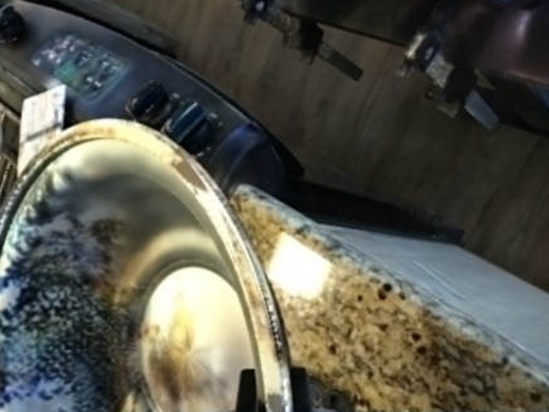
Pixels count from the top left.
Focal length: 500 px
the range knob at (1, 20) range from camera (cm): 85.1
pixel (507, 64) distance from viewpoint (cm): 39.4
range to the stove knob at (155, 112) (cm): 57.8
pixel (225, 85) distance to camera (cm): 177.2
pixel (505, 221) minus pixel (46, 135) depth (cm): 46.8
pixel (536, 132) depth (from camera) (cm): 105.1
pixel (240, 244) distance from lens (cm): 17.1
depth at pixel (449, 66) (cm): 44.4
